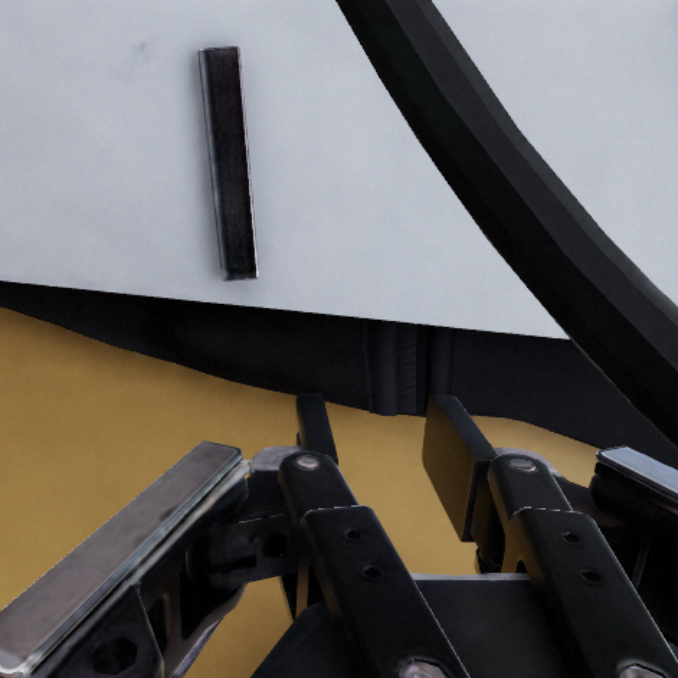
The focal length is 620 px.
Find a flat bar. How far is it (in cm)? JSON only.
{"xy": [216, 107], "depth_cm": 15.6}
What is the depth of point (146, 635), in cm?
8.1
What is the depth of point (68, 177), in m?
0.165
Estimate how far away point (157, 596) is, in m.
0.097
